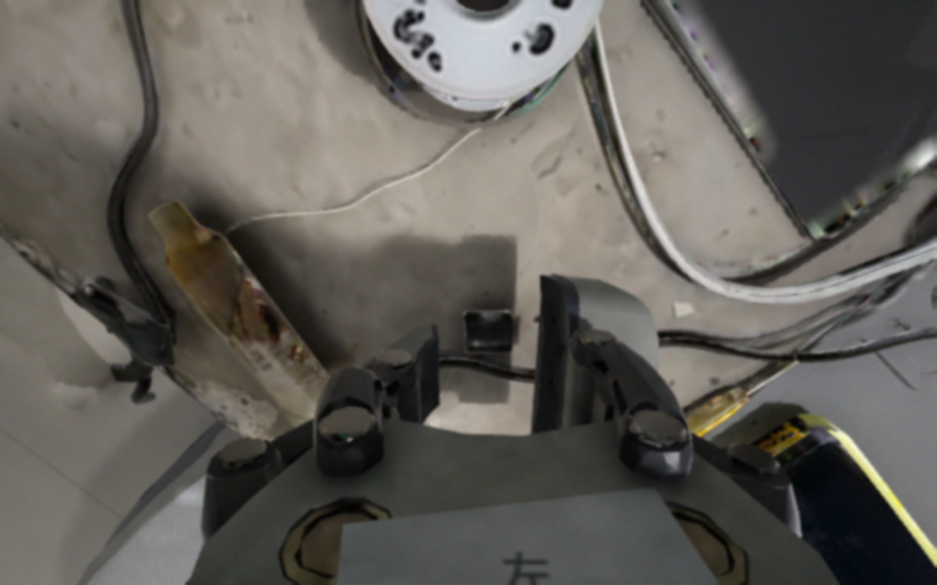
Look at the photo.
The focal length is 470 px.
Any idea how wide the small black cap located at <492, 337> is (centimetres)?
Probably around 1.5 centimetres.
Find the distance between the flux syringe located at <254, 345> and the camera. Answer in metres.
About 0.143 metres.
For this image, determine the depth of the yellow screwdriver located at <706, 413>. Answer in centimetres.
Around 16.6 centimetres.
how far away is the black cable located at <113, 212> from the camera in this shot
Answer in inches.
5.8 inches from the camera.
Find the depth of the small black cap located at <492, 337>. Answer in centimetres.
Estimated at 14.9 centimetres.
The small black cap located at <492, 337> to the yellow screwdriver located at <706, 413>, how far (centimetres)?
Just about 8.4 centimetres.
